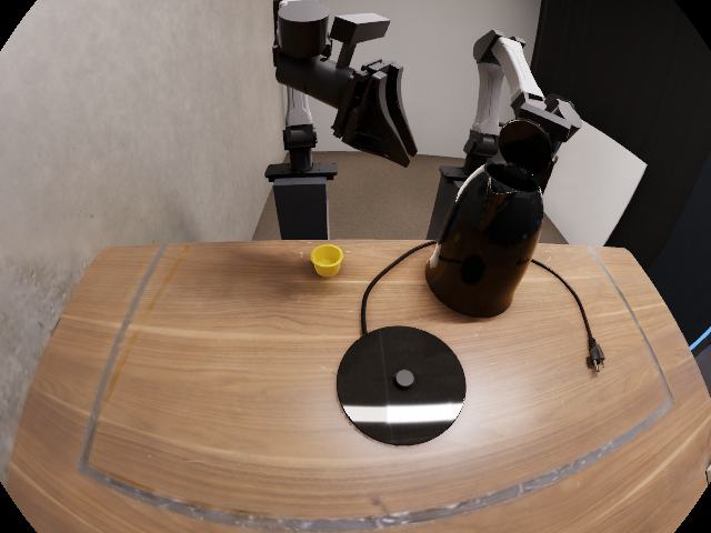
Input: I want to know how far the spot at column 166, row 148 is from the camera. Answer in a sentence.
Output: That's 78.0 cm.
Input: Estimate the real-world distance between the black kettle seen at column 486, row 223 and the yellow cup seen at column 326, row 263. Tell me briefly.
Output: roughly 27.8 cm
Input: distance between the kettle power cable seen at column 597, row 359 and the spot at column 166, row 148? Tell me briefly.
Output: Looks like 127.7 cm.
